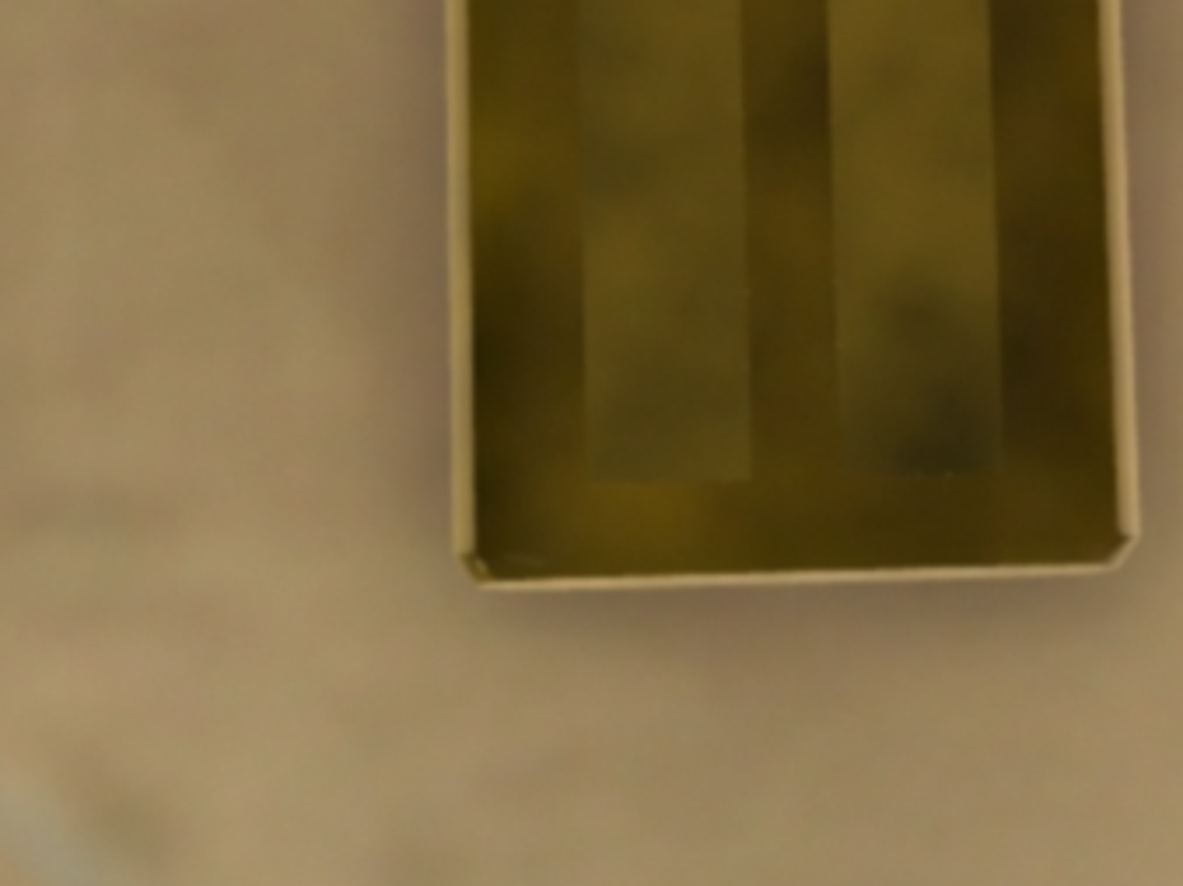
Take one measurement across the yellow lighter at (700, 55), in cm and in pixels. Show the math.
Physical span ≈ 2.3 cm
Edges: (448, 59), (1119, 50)
Span in the image = √((1119 − 448)² + (59 − 50)²) = 671 px
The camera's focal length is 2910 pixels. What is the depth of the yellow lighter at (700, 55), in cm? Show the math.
Distance from the camera = focal length × physical span / span in the image = 2910 × 2.3 / 671 = 10.0 cm
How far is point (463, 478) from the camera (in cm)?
10.0
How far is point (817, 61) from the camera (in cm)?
9.9
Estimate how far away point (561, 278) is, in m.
0.10
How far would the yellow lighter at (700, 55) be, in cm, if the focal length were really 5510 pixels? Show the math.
Distance from the camera = focal length × physical span / span in the image = 5510 × 2.3 / 671 = 18.9 cm
